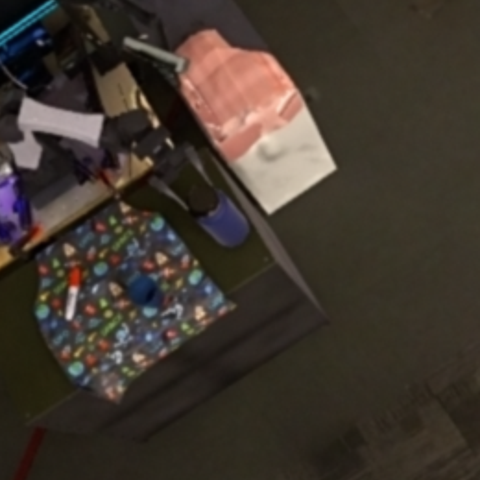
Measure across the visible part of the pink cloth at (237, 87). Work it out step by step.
Physical size ≈ 35.0 cm
Edge pixels: (200, 31), (267, 132)
Apparent size = √((267 - 200)² + (132 - 31)²) = 121 px
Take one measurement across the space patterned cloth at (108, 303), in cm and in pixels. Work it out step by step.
Physical size ≈ 43.6 cm
Edge pixels: (51, 351), (182, 243)
Apparent size = √((182 - 51)² + (351 - 243)²) = 170 px
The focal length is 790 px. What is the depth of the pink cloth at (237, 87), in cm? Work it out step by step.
Depth = focal length · physical size / apparent size = 790 · 35.0 / 121 = 228.5 cm
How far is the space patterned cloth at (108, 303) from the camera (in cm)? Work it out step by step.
Depth = focal length · physical size / apparent size = 790 · 43.6 / 170 = 202.6 cm
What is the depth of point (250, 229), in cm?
200.3
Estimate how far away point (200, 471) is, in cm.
262.5
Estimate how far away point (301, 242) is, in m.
2.774
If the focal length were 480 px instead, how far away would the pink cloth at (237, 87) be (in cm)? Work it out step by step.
Depth = focal length · physical size / apparent size = 480 · 35.0 / 121 = 138.8 cm
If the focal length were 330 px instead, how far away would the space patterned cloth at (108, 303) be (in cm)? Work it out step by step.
Depth = focal length · physical size / apparent size = 330 · 43.6 / 170 = 84.6 cm
